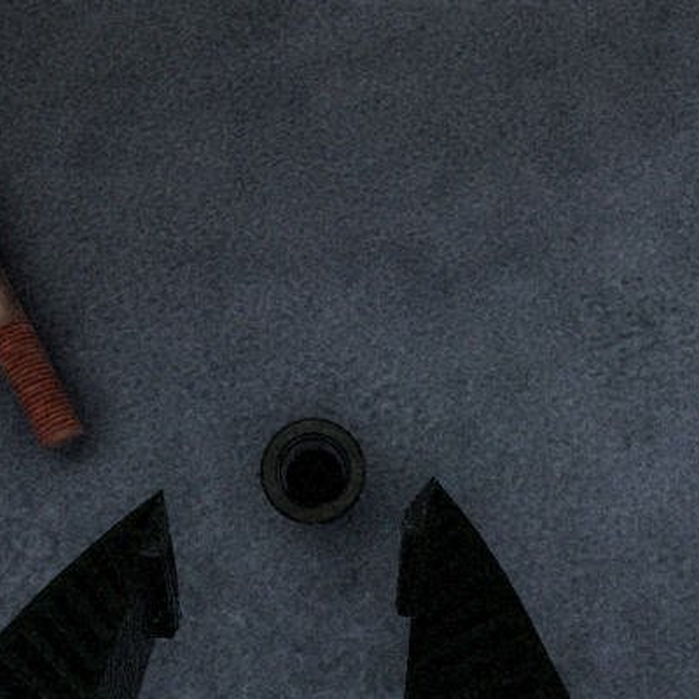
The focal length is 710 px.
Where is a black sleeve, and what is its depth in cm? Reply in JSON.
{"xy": [276, 484], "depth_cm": 11.9}
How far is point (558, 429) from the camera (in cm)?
15.8
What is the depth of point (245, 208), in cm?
17.1
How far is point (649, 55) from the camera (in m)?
0.180
